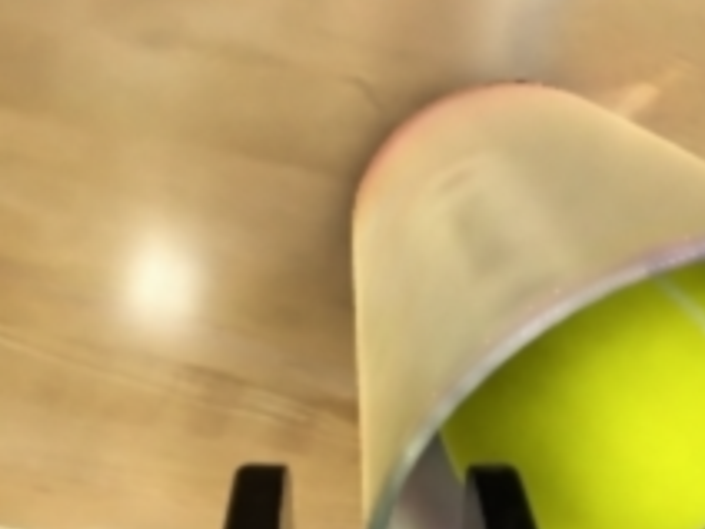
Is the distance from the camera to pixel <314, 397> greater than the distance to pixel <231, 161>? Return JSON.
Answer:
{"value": true}
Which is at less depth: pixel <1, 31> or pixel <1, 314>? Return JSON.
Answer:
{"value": "pixel <1, 31>"}
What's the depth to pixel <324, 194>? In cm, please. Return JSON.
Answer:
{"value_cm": 22.2}
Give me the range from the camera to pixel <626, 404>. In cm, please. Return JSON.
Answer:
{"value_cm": 12.7}
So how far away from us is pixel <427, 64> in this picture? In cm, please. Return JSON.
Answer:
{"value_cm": 20.9}
